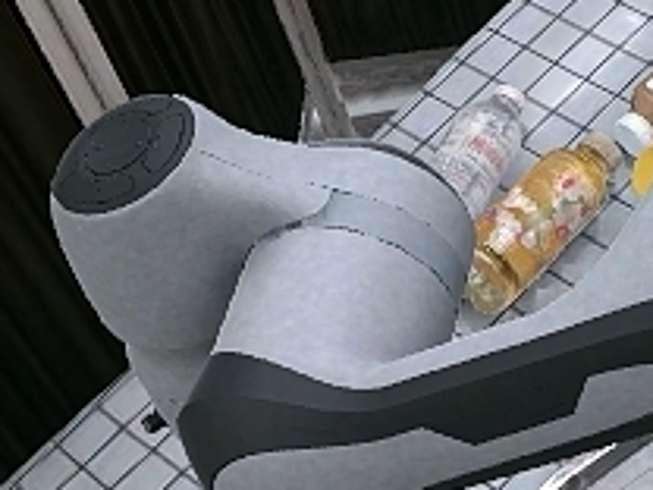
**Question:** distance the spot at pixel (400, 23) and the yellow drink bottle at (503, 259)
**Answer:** About 1.09 metres.

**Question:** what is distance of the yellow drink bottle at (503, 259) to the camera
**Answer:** About 1.49 metres.

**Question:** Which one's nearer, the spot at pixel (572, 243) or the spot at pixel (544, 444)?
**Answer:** The spot at pixel (544, 444).

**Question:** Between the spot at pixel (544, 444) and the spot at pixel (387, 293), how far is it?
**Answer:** About 0.10 metres.

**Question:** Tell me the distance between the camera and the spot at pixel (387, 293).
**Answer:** About 0.75 metres.

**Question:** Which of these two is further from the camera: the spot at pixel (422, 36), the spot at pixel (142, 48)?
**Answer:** The spot at pixel (422, 36).

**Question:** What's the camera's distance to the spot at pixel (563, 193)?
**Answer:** About 1.51 metres.

